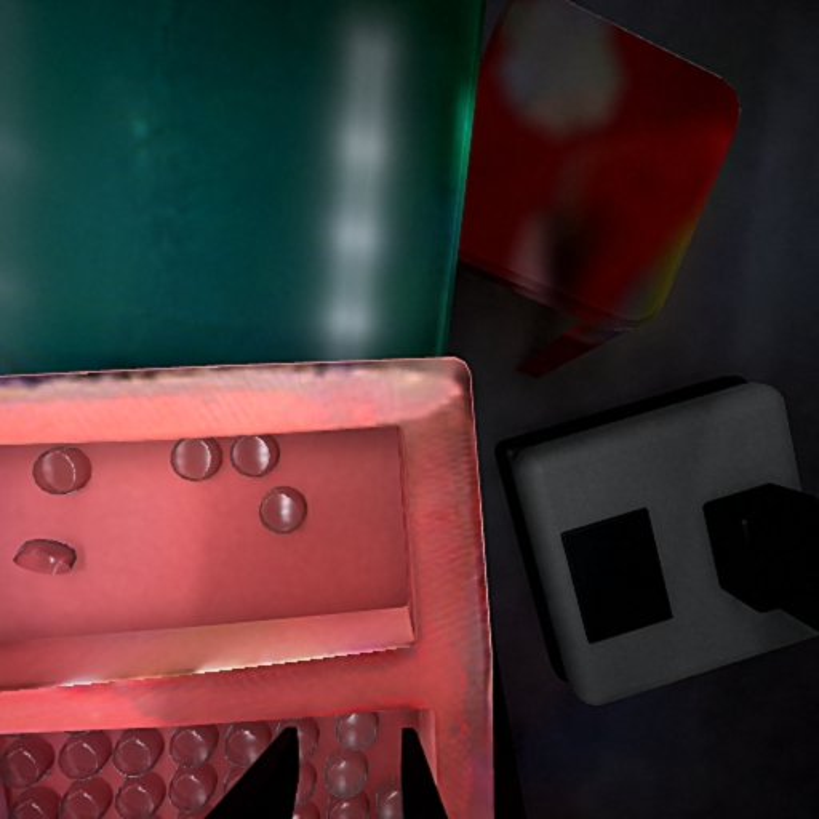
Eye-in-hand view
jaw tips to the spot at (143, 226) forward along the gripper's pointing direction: 0.05 meters
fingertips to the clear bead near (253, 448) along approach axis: 0.03 meters
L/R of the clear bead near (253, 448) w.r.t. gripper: left
